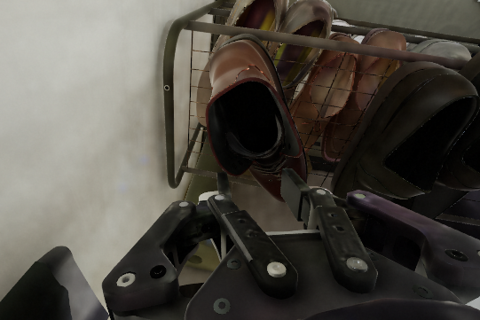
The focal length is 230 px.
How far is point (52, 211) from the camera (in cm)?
15.2
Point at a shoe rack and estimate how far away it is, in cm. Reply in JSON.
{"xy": [401, 55], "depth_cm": 31.0}
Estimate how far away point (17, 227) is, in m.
0.127
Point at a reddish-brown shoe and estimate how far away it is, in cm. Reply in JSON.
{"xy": [254, 144], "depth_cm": 38.4}
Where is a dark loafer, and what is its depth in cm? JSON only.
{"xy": [406, 125], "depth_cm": 28.8}
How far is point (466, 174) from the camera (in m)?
0.301
